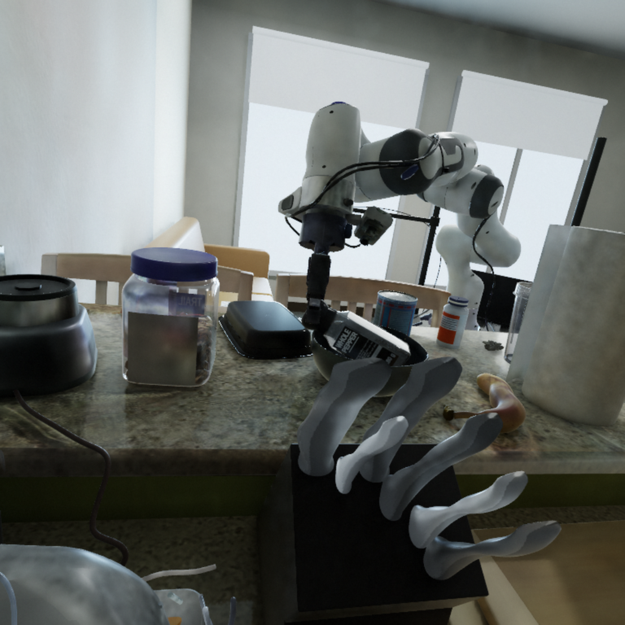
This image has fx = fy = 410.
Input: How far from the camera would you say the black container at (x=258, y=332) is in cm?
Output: 70.3
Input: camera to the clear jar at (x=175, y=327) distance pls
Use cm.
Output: 54.2
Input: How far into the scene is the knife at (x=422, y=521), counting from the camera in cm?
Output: 26.0
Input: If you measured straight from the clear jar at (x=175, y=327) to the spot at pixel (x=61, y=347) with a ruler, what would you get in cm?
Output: 13.9
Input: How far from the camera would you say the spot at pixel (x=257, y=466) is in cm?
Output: 46.1
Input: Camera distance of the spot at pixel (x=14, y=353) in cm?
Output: 49.1
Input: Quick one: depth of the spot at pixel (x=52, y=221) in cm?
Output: 104.4
